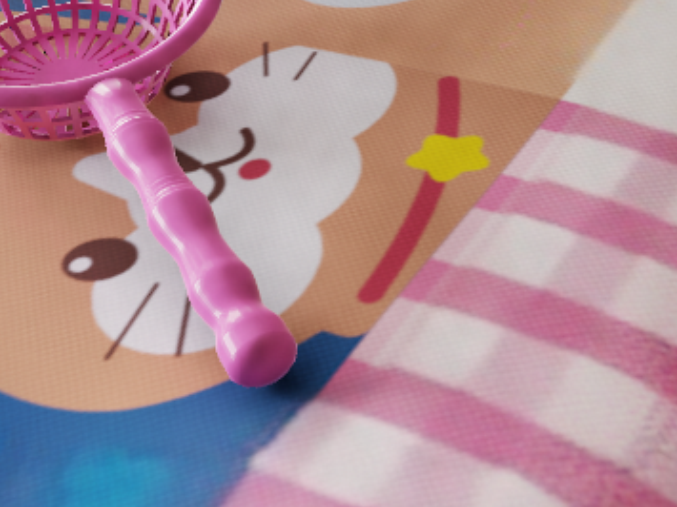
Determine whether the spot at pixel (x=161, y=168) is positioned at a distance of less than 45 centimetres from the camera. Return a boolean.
True
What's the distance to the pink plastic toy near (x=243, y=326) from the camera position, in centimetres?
24.4
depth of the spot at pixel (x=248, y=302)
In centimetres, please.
25.0
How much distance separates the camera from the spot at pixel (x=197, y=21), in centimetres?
30.6
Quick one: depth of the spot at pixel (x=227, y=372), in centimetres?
24.5
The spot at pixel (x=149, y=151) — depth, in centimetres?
27.5
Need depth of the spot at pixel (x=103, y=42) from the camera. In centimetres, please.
34.9
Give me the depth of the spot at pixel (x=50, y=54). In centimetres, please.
34.6
